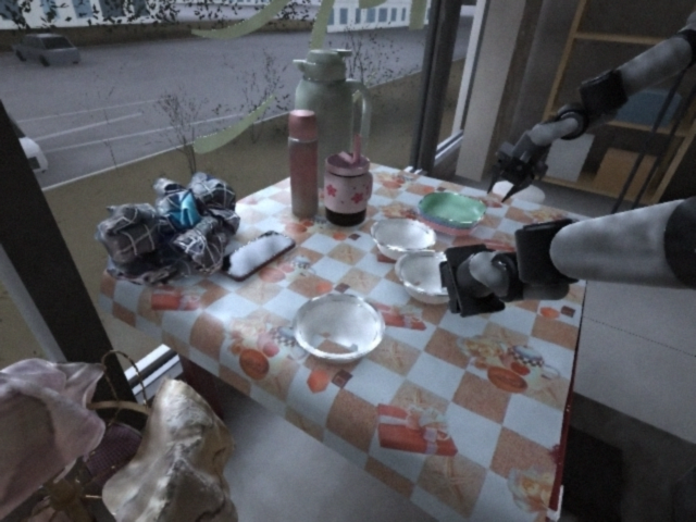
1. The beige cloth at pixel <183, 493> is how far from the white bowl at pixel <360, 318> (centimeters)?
32.3
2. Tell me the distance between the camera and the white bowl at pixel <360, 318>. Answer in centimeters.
61.6
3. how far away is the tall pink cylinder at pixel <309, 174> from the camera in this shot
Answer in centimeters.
85.8
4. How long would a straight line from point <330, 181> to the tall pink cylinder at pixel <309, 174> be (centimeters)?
5.7
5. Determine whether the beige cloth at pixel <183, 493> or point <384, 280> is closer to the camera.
beige cloth at pixel <183, 493>
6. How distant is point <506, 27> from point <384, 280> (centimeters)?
195.3
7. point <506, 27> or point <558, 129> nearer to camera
point <558, 129>
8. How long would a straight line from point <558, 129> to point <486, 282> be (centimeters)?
41.7
